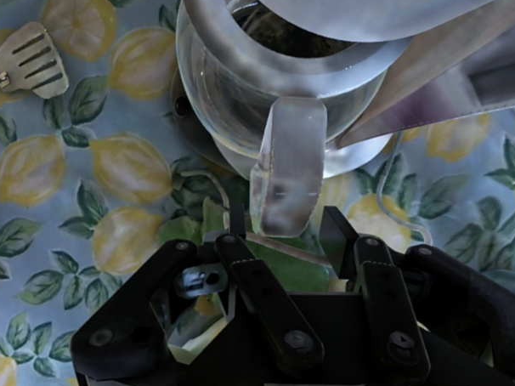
How much farther forward along the gripper's pointing direction is the spatula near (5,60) than the fingertips? [millimeters]
Answer:
192 mm forward.
How far in front of the end effector tip, along its axis, is pixel (52,364)? [millimeters]
Answer:
Around 81 mm forward.
Operator check: the spatula left or right of TCP?
Answer:
Pretty sure it's left.
